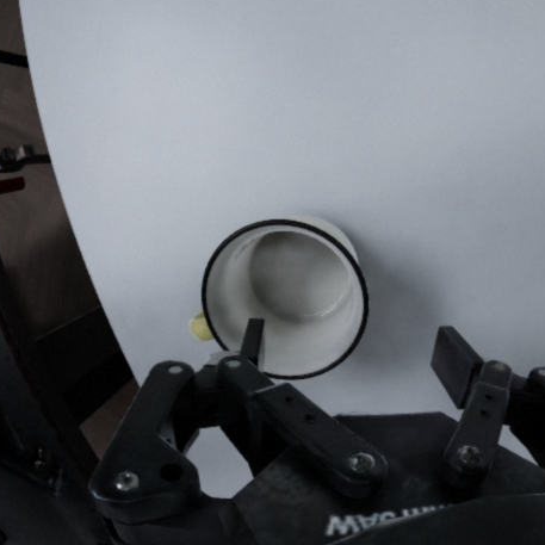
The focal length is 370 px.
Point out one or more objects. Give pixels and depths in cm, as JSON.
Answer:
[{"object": "yellow cup", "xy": [296, 308], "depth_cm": 28.6}]

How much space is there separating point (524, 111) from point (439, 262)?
0.139m

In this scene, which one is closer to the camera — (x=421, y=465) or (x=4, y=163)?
(x=421, y=465)

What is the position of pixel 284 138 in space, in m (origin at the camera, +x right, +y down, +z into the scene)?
(0.009, -0.100, 0.266)

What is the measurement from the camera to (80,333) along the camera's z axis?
1.614ft

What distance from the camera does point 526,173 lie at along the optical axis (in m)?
0.229

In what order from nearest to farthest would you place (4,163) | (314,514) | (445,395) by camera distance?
(314,514)
(445,395)
(4,163)

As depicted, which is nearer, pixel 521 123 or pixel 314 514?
pixel 314 514

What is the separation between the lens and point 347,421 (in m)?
0.092

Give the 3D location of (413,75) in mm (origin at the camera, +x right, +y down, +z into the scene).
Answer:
(103, -144, 232)

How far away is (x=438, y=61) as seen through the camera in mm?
225

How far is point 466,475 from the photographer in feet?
0.208

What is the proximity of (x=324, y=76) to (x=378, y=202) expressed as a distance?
10.2cm

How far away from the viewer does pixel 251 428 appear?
0.099 m

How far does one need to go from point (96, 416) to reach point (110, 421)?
81mm

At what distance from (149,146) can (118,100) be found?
0.056m

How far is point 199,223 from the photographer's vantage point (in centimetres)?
29.8

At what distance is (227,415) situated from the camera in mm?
114
